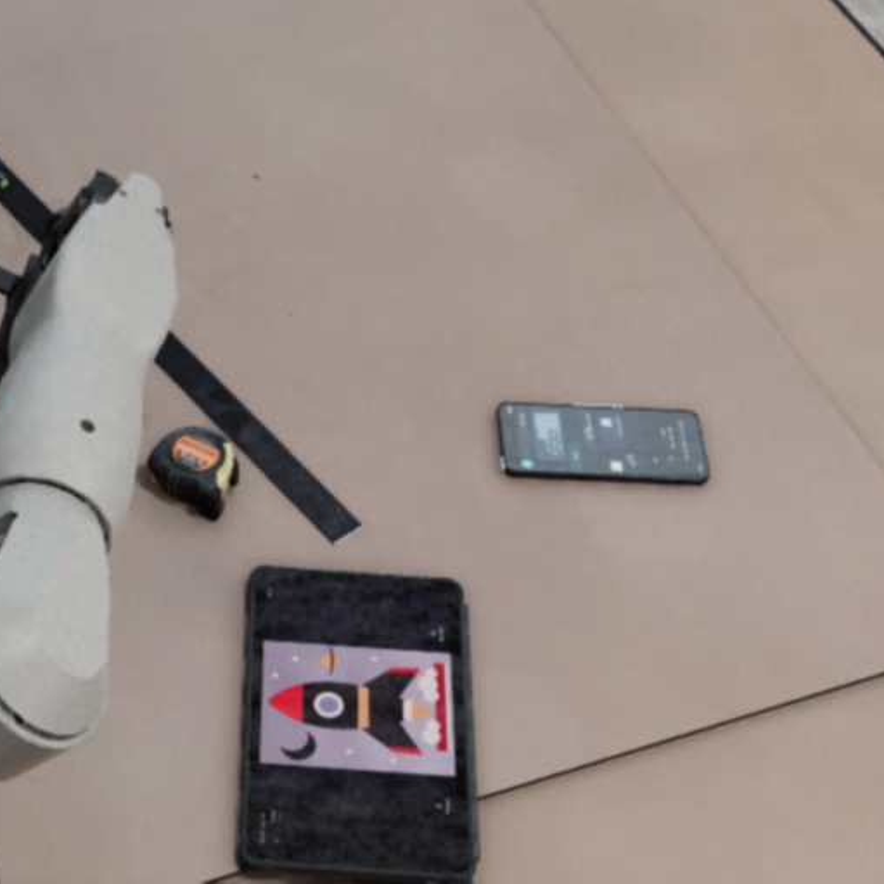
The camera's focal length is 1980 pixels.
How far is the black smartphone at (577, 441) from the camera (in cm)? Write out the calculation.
Actual size: about 17.5 cm
Edge pixels: (498, 438), (705, 448)
Size in pixels = sqrt((705 - 498)^2 + (448 - 438)^2) = 207 px
Depth = focal length * actual size / size in pixels = 1980 * 17.5 / 207 = 167.4 cm
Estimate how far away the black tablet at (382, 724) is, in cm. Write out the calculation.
Actual size: about 17.0 cm
Edge pixels: (244, 719), (473, 728)
Size in pixels = sqrt((473 - 244)^2 + (728 - 719)^2) = 229 px
Depth = focal length * actual size / size in pixels = 1980 * 17.0 / 229 = 147.0 cm
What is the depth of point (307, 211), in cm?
183.3
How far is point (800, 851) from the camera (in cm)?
143.8
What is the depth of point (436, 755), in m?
1.45
